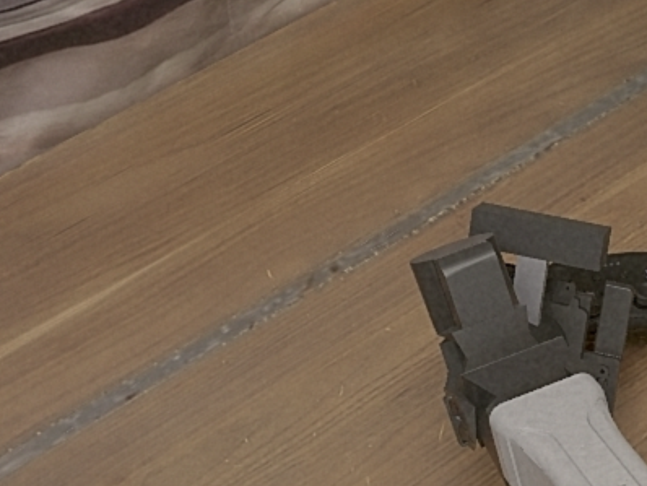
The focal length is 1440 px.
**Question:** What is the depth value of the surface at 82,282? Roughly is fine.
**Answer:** It's about 1.23 metres away.

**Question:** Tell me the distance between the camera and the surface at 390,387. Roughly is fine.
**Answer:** Maybe 1.13 metres.

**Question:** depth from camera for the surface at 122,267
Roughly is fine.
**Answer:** Looks like 1.24 metres.

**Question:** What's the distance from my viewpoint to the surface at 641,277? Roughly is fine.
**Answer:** I'd say 1.11 metres.

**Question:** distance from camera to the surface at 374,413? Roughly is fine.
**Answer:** 1.12 metres from the camera.

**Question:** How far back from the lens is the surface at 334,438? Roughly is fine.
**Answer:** The surface at 334,438 sits about 1.11 metres away.

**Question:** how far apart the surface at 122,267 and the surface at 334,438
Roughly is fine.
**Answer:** roughly 0.25 metres

